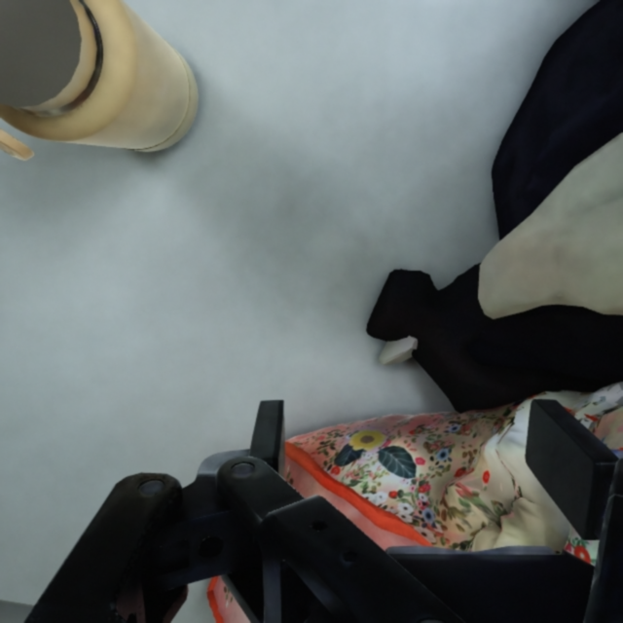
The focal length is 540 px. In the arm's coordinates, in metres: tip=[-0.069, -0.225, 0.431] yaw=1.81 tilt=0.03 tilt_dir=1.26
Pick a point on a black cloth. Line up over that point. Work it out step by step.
Black cloth: at (483, 355)
Where the gripper would land: (330, 248)
Offset right in the picture ≈ 0.131 m
Offset up in the picture ≈ -0.087 m
Picture right, in the arm's axes = (cos(yaw), sin(yaw)) = (cos(1.81), sin(1.81)) = (-0.237, 0.972)
Picture up, in the arm's axes = (-sin(yaw), cos(yaw)) = (-0.972, -0.237)
Move = offset right · picture right + offset up · picture up = 0.131 · (-0.237, 0.972) + (-0.087) · (-0.972, -0.237) = (0.054, 0.148) m
Target = tip + move = (-0.069, -0.225) + (0.054, 0.148) = (-0.015, -0.077) m
Length of the move = √(0.054² + 0.148²) = 0.158 m
Lined up before moving (within 0.02 m)? 0.158 ≥ 0.02, so no
